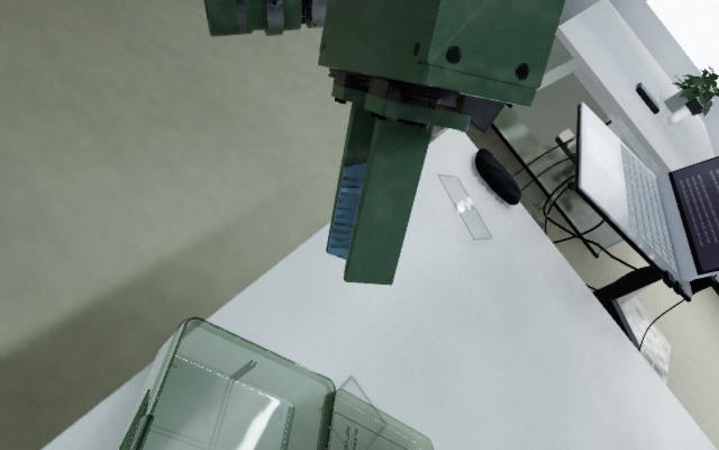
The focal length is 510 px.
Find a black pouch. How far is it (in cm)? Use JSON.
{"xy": [497, 181], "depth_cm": 79.2}
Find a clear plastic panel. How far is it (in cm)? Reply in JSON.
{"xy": [453, 186], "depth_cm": 72.7}
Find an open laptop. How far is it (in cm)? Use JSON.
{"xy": [625, 188], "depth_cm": 92.4}
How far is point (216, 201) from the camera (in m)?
1.427
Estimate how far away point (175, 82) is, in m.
1.558
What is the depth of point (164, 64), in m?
1.565
